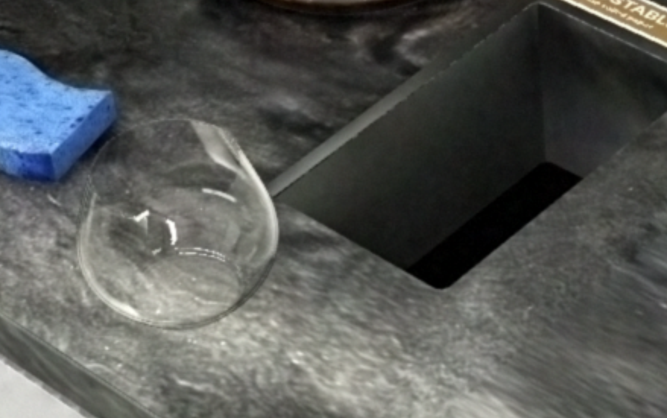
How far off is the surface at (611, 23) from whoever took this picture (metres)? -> ~1.81 meters
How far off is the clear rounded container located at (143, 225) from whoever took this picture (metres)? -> ~1.55 meters
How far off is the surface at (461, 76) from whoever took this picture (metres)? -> ~1.82 meters
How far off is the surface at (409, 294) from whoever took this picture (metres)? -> ~1.63 meters
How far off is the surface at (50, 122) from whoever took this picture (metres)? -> ~1.74 meters
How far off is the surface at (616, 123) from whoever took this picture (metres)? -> ~1.86 meters
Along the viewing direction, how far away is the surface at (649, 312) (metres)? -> ~1.60 meters
